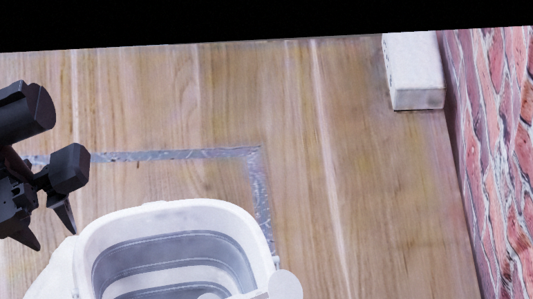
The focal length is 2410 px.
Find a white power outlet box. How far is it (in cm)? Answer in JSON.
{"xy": [415, 83], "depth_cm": 332.9}
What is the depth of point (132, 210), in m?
2.969
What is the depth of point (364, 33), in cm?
123.2
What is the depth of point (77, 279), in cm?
290.0
